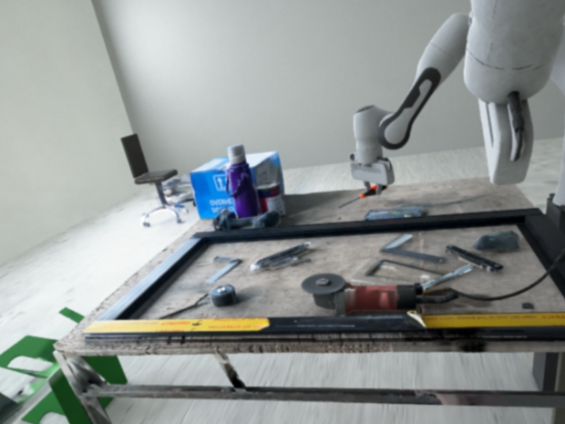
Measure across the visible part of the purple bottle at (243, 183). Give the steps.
Actual span ≈ 10.7 cm
Endpoints: (226, 187), (254, 182)
Span in pixels = √((254 − 226)² + (187 − 182)²) = 28 px
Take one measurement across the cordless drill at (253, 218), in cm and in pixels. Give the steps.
Actual span ≈ 24.6 cm
Endpoints: (214, 218), (280, 218)
Span in pixels = 280 − 214 = 66 px
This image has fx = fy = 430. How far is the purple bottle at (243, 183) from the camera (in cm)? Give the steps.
Distance = focal length × actual span / span in pixels = 430 × 10.7 / 28 = 164.3 cm
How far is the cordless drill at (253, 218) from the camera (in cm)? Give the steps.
Distance = focal length × actual span / span in pixels = 430 × 24.6 / 66 = 160.3 cm
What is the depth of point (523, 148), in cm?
43.6
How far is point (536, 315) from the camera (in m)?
0.815
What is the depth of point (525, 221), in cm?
127.7
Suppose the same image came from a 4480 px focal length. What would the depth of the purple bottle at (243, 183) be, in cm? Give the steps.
Distance = focal length × actual span / span in pixels = 4480 × 10.7 / 28 = 1712.0 cm
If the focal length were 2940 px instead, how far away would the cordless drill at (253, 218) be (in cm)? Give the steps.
Distance = focal length × actual span / span in pixels = 2940 × 24.6 / 66 = 1095.8 cm
